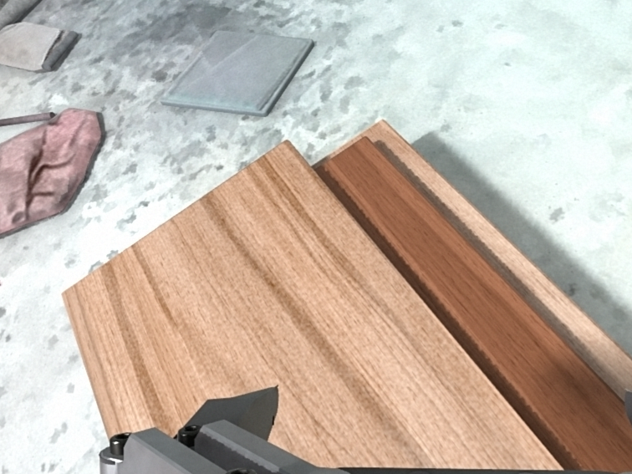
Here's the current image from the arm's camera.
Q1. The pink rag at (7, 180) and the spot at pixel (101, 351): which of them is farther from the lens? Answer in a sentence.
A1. The pink rag at (7, 180) is deeper.

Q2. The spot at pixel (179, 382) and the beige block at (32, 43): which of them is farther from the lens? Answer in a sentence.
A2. The beige block at (32, 43) is deeper.

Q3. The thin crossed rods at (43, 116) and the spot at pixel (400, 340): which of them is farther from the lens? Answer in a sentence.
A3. The thin crossed rods at (43, 116) is deeper.

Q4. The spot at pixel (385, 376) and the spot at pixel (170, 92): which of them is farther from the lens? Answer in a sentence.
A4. The spot at pixel (170, 92) is deeper.

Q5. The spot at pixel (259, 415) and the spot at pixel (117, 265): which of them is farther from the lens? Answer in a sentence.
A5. The spot at pixel (117, 265) is deeper.

